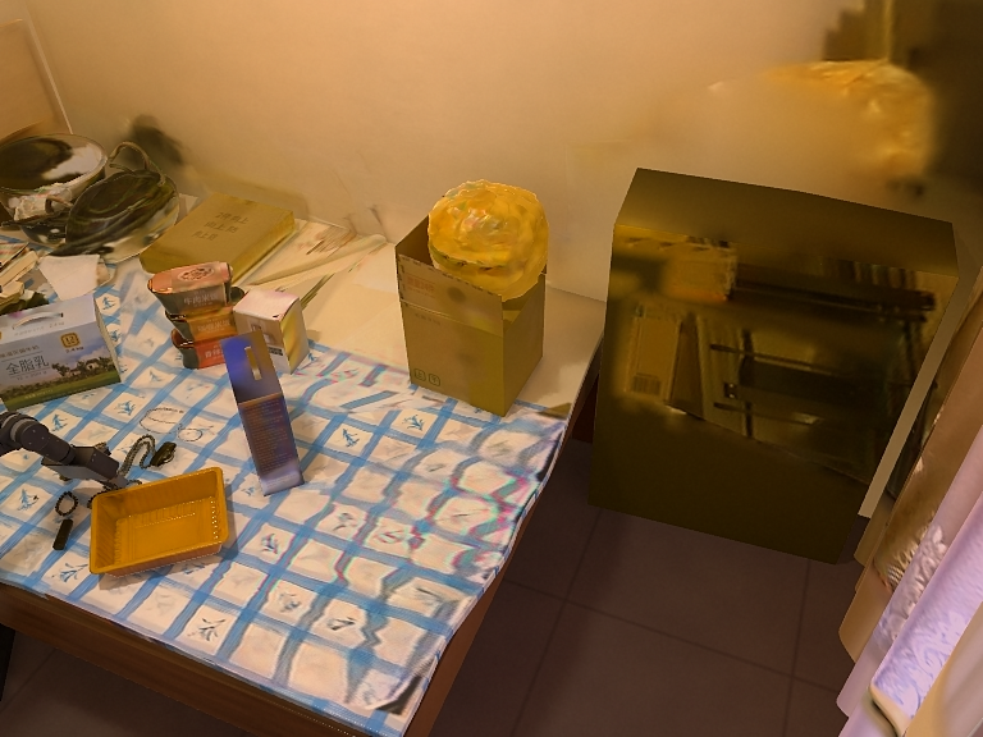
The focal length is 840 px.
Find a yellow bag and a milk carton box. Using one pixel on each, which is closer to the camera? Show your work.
Yellow bag: at (480, 216), depth ≈ 183.2 cm
Milk carton box: at (86, 349), depth ≈ 211.2 cm
Depths: 183.2 < 211.2
Closer to the camera: yellow bag
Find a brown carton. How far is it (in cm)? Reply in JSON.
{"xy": [458, 356], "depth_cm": 202.8}
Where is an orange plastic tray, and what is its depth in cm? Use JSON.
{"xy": [145, 521], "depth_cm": 185.7}
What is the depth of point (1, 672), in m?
2.11
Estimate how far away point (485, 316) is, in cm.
189.6
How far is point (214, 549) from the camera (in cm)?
177.3
